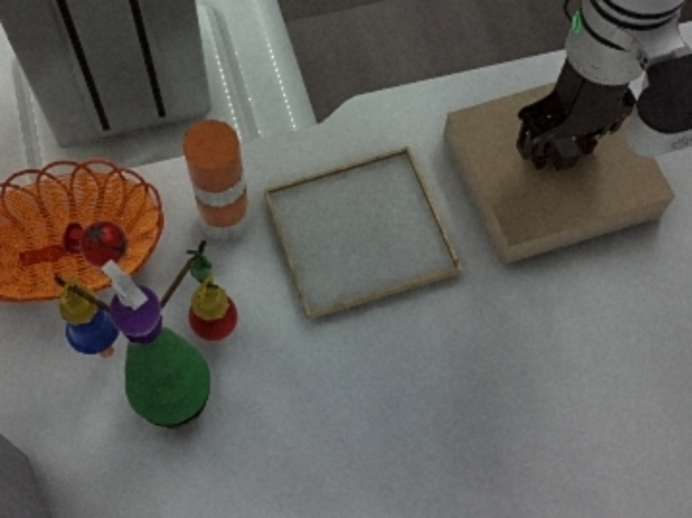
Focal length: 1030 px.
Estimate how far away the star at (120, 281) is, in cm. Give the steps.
Real span: about 3.2 cm
Opposite edges: (106, 263), (138, 305)
Apparent span = sqrt((138 - 106)^2 + (305 - 263)^2) = 53 px
Depth = focal length * real span / apparent span = 1030 * 3.2 / 53 = 62.2 cm
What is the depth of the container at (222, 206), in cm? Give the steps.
Real span: about 4.1 cm
Opposite edges: (198, 212), (248, 201)
Apparent span = sqrt((248 - 198)^2 + (212 - 201)^2) = 51 px
Depth = focal length * real span / apparent span = 1030 * 4.1 / 51 = 82.8 cm
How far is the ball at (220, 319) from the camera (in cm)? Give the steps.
Real span: about 3.9 cm
Opposite edges: (189, 326), (238, 316)
Apparent span = sqrt((238 - 189)^2 + (326 - 316)^2) = 50 px
Depth = focal length * real span / apparent span = 1030 * 3.9 / 50 = 80.3 cm
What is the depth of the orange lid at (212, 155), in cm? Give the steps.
Real span: about 5.6 cm
Opposite edges: (206, 121), (220, 192)
Apparent span = sqrt((220 - 206)^2 + (192 - 121)^2) = 72 px
Depth = focal length * real span / apparent span = 1030 * 5.6 / 72 = 80.1 cm
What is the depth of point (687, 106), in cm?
60.8
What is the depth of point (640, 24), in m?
0.632
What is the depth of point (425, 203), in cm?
87.0
